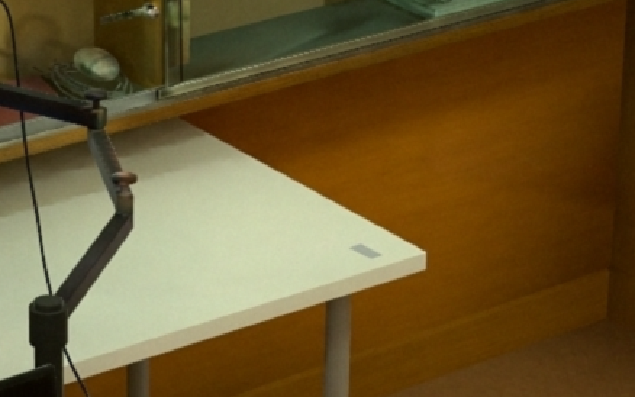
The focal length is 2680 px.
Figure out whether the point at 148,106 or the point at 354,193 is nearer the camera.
The point at 148,106
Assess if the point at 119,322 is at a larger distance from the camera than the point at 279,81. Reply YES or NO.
NO
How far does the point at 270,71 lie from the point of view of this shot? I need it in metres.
4.51 meters
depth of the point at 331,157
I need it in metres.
5.05 meters
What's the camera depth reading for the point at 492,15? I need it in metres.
4.78 meters
